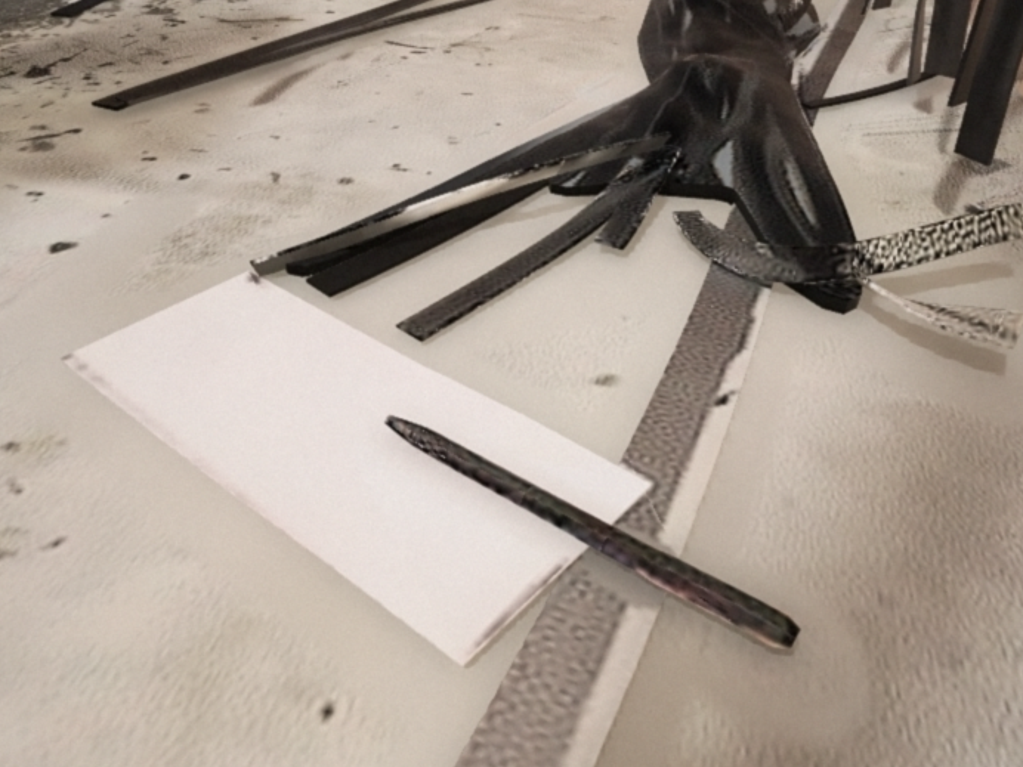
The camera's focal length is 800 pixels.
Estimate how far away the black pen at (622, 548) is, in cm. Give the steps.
Actual size: about 12.8 cm
Edges: (387, 426), (796, 639)
Size in pixels = sqrt((796 - 387)^2 + (639 - 426)^2) = 461 px
Distance from the camera = focal length * actual size / size in pixels = 800 * 12.8 / 461 = 22.2 cm
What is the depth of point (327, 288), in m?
0.30
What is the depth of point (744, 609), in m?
0.19
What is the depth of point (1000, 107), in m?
0.33
